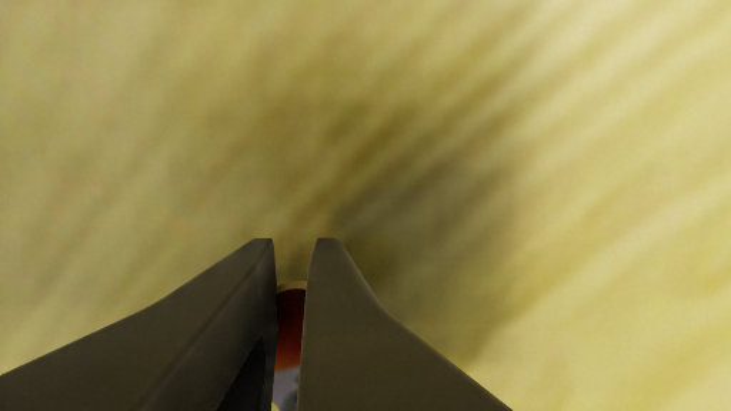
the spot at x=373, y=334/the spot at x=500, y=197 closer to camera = spot at x=373, y=334
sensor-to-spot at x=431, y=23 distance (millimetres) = 104
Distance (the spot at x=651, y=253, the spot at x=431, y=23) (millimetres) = 54
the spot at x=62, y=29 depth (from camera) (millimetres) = 105
